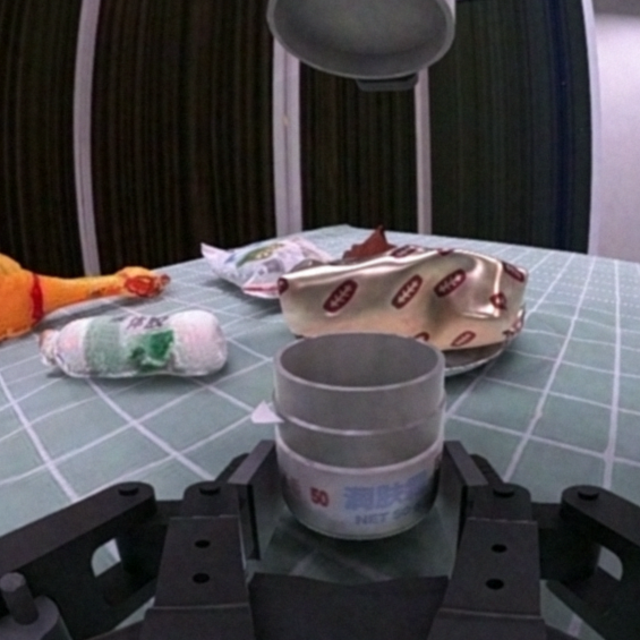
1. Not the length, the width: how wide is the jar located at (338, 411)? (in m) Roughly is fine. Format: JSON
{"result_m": 0.04}
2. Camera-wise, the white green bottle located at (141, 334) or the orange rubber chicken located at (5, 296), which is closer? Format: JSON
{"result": "white green bottle"}
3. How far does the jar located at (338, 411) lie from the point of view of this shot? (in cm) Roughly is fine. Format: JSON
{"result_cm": 9}
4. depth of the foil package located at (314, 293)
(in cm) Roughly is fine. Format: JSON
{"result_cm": 23}
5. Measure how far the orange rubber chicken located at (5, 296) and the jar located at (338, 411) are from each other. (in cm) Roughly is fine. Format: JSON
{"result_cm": 34}
